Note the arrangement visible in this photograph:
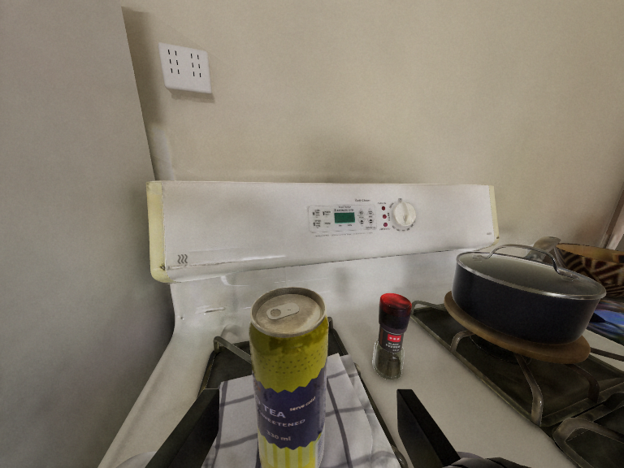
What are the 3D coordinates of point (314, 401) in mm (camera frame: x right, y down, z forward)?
(2, 115, 131)

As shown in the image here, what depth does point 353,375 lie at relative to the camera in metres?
0.241

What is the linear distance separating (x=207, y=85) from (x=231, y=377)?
0.572 m

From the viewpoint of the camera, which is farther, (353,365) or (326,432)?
(353,365)

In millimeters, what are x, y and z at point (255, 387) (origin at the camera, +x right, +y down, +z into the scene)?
(-39, 106, 133)

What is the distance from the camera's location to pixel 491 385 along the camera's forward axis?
0.266 metres

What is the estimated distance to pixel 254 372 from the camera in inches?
5.07

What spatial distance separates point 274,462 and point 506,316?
350 millimetres

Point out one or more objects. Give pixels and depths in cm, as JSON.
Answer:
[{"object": "glass saucepan lid", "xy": [478, 262], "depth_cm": 33.9}, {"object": "spice jar", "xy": [394, 353], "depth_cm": 26.7}, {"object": "burner grate", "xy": [565, 428], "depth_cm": 20.7}, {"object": "black saucepan", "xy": [539, 310], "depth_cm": 26.2}, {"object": "can", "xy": [291, 377], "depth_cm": 11.7}]

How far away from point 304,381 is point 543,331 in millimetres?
359

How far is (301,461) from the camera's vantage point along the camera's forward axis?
0.139 meters

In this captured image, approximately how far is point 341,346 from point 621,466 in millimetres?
310

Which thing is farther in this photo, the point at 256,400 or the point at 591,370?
the point at 591,370

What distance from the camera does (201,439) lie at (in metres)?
0.077

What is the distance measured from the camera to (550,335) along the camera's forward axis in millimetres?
264

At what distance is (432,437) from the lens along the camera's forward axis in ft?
0.222

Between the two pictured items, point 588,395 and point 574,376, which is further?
point 574,376

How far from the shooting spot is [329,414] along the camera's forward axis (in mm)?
199
